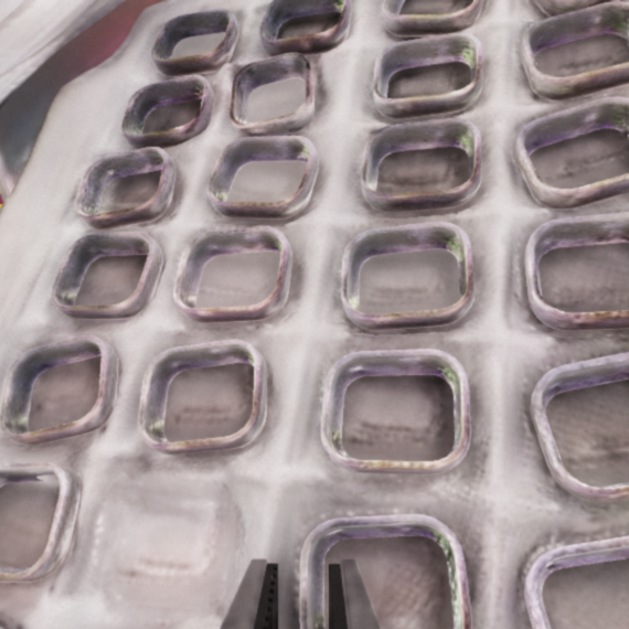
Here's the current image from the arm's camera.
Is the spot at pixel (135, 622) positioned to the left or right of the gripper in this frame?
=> The answer is left.
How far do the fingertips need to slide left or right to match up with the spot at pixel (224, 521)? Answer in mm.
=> 29 millimeters left or so.
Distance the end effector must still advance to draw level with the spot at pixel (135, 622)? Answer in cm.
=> Still 3.3 centimeters.
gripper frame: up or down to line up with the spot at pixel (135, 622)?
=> Move down.
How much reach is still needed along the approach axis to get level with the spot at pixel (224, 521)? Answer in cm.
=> Looks like 4.6 centimeters.
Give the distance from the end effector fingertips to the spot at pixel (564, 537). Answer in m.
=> 0.077 meters in a straight line.
